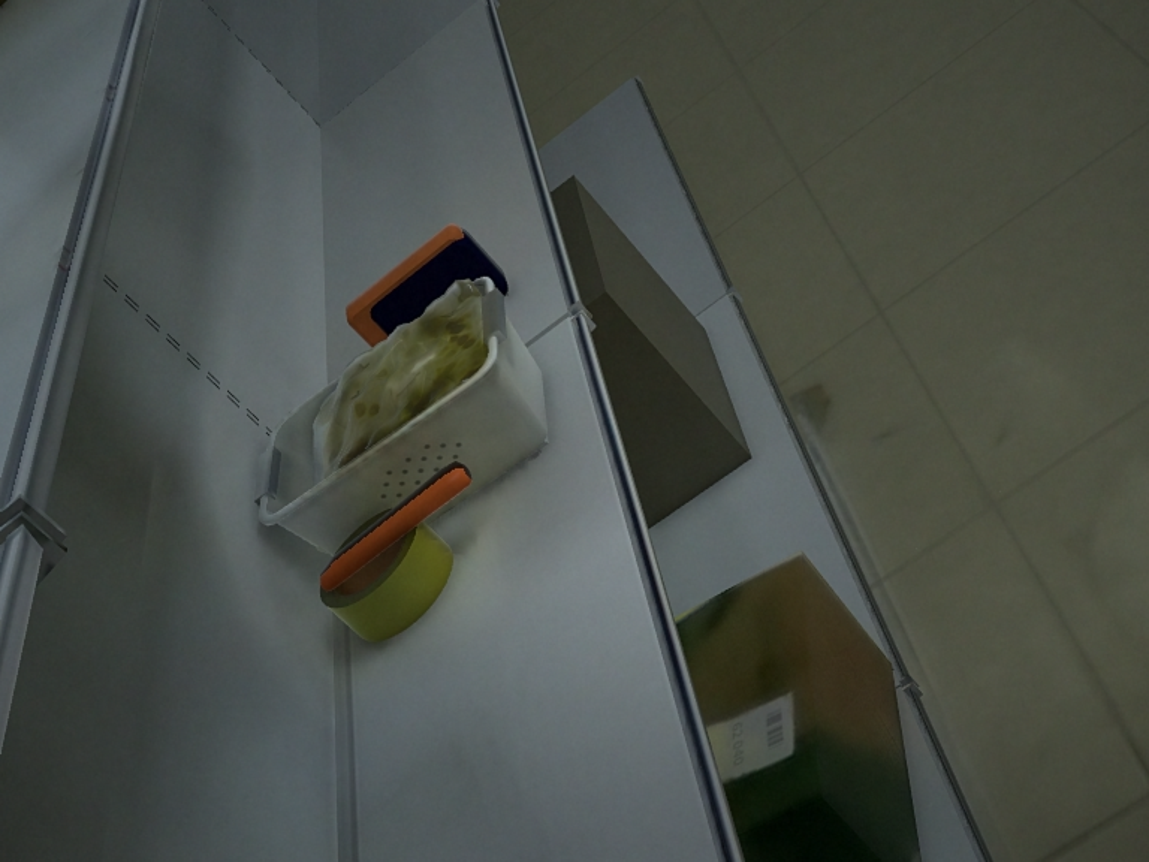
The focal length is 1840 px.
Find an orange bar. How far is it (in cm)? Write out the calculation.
Position in the image: (356, 558)
Edges: (320, 585), (466, 468)
Size in pixels = √((466 - 320)² + (585 - 468)²) = 187 px
True size ≈ 15.0 cm
Distance = focal length · true size / size in pixels = 1840 · 15.0 / 187 = 147.6 cm
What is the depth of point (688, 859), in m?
1.060
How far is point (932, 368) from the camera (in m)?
2.440
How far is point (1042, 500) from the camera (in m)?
2.135
